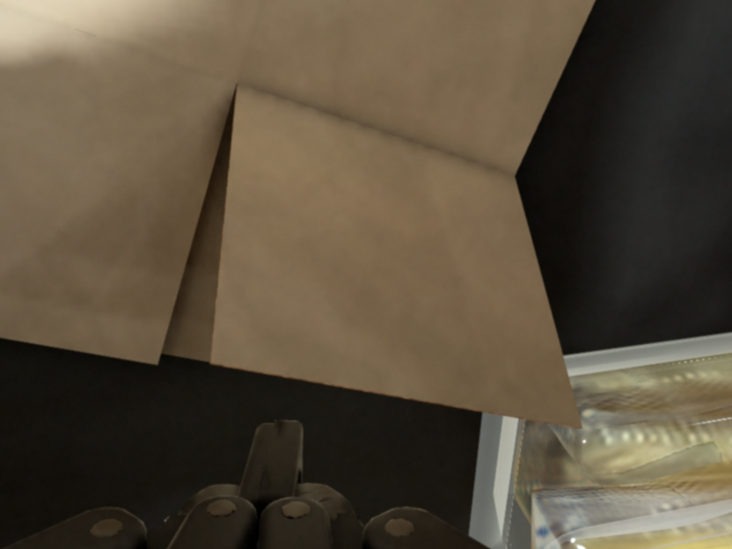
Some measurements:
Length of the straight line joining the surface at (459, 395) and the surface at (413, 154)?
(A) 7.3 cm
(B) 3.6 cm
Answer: A
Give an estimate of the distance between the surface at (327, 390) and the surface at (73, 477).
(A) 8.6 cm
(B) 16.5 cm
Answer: A
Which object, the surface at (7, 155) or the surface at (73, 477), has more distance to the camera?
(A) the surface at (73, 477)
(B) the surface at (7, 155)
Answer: A
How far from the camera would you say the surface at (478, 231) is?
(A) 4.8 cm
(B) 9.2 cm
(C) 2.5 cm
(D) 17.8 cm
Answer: D
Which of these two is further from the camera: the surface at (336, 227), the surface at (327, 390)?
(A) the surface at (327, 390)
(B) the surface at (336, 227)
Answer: A
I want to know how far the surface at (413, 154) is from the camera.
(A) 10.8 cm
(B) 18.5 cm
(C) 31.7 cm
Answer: B
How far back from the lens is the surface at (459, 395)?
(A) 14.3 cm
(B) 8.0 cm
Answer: A
